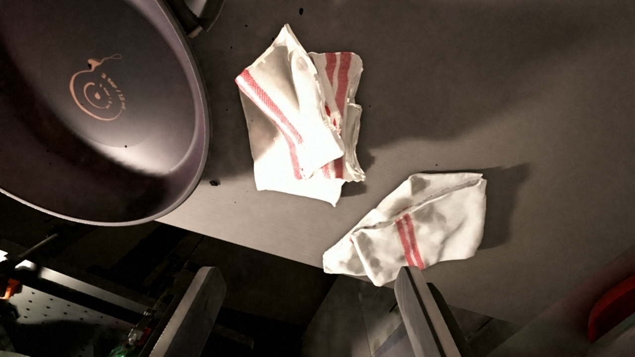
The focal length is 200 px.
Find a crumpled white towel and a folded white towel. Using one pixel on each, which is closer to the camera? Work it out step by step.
Crumpled white towel: pixel (301, 101), depth ≈ 19.5 cm
Folded white towel: pixel (451, 210), depth ≈ 29.8 cm
Compare the depths: 19.5 < 29.8
Closer: crumpled white towel
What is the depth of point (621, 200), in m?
0.310
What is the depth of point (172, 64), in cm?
23.0
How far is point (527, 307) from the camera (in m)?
0.413
